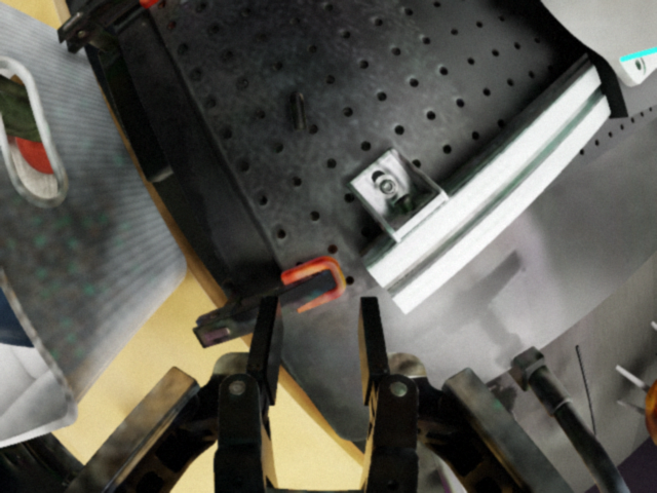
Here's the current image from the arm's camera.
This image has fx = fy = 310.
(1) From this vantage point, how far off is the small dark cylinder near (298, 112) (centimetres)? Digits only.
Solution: 17.9
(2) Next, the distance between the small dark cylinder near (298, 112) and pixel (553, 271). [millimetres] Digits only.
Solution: 254
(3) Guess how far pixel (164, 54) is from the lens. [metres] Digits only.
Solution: 0.184
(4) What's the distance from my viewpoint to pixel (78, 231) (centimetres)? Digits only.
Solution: 12.9
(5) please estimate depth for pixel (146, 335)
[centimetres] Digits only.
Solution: 25.5
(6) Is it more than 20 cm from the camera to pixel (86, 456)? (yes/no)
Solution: yes
